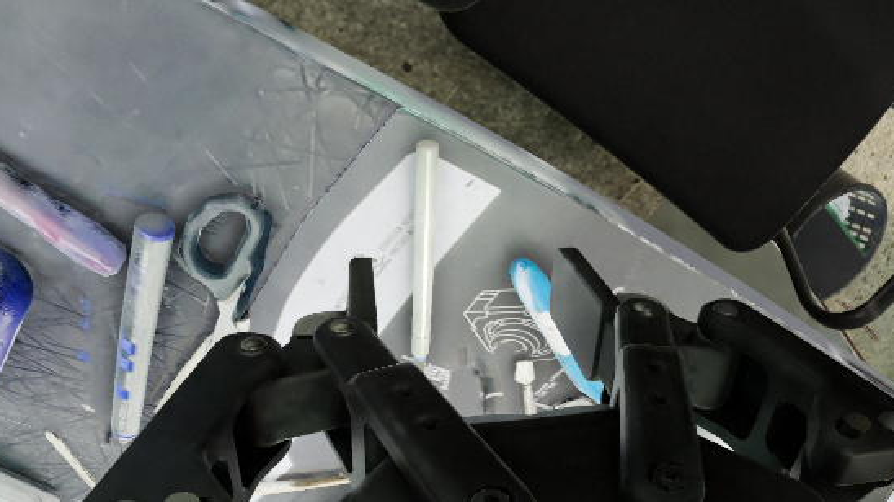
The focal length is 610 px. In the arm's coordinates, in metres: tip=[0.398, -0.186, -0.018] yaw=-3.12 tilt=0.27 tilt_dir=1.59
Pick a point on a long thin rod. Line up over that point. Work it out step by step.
Long thin rod: at (420, 310)
Going straight down, the gripper lands at: (437, 164)
Offset right in the picture: about -0.005 m
Offset up in the picture: about -0.065 m
Picture right, in the arm's axes = (cos(yaw), sin(yaw)) = (cos(-3.12), sin(-3.12)) = (-1.000, -0.022)
Picture up, in the arm's axes = (-sin(yaw), cos(yaw)) = (0.022, -1.000)
Move = offset right * picture right + offset up * picture up = -0.005 * (-1.000, -0.022) + (-0.065) * (0.022, -1.000) = (0.004, 0.065) m
Goal = tip + move = (0.398, -0.186) + (0.004, 0.065) = (0.402, -0.121) m
Length of the move = sqrt(0.004^2 + 0.065^2) = 0.065 m
Lined up to begin with (within 0.02 m)? 0.065 >= 0.02, so no
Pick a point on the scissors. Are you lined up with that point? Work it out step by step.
Scissors: at (198, 266)
Going straight down, the gripper lands at: (437, 164)
Offset right in the picture: about -0.095 m
Offset up in the picture: about -0.040 m
Picture right, in the arm's axes = (cos(yaw), sin(yaw)) = (cos(-3.12), sin(-3.12)) = (-1.000, -0.022)
Picture up, in the arm's axes = (-sin(yaw), cos(yaw)) = (0.022, -1.000)
Move = offset right * picture right + offset up * picture up = -0.095 * (-1.000, -0.022) + (-0.040) * (0.022, -1.000) = (0.094, 0.042) m
Goal = tip + move = (0.398, -0.186) + (0.094, 0.042) = (0.492, -0.144) m
Length of the move = sqrt(0.094^2 + 0.042^2) = 0.103 m
Lined up (within 0.02 m)? 0.103 >= 0.02, so no
